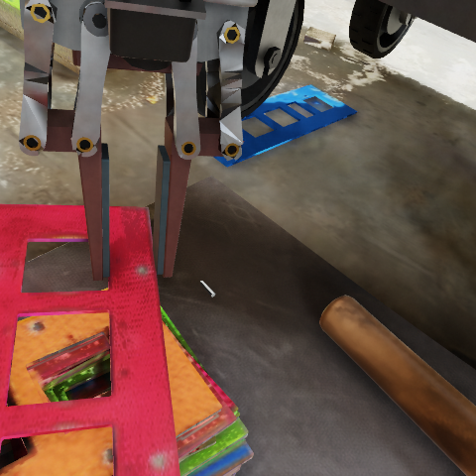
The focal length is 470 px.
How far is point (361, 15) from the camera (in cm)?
68.1
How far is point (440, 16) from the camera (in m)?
0.270
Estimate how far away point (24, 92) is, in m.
0.165
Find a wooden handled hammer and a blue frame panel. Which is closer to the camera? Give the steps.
Wooden handled hammer: at (411, 394), depth ≈ 25.1 cm
Blue frame panel: at (293, 97), depth ≈ 62.5 cm
Compare the depths: 25.1 < 62.5
Closer: wooden handled hammer
